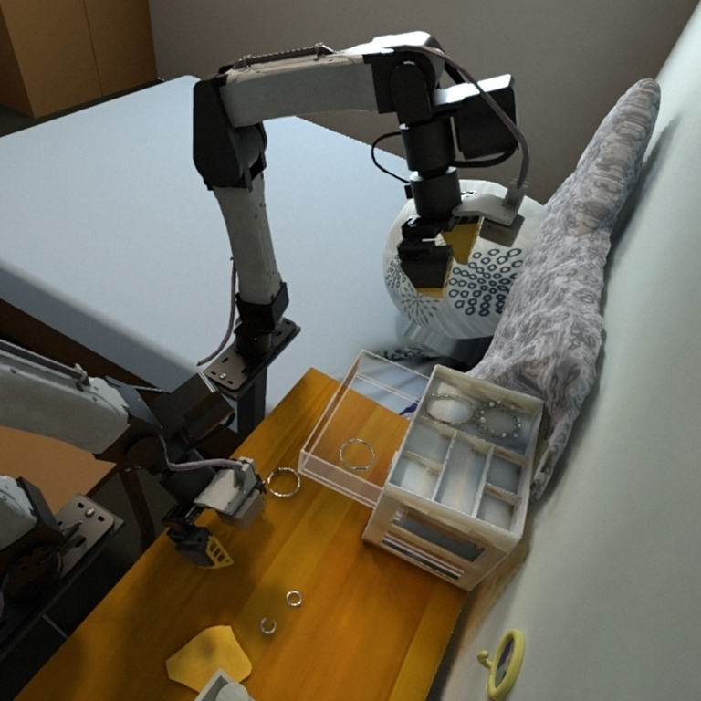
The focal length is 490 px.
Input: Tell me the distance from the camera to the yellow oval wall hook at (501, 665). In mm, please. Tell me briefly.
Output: Approximately 448 mm.
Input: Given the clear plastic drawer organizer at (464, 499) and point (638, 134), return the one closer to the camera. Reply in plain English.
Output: The clear plastic drawer organizer at (464, 499), by the look of it.
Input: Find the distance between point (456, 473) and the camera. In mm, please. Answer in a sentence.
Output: The camera is 636 mm from point (456, 473).
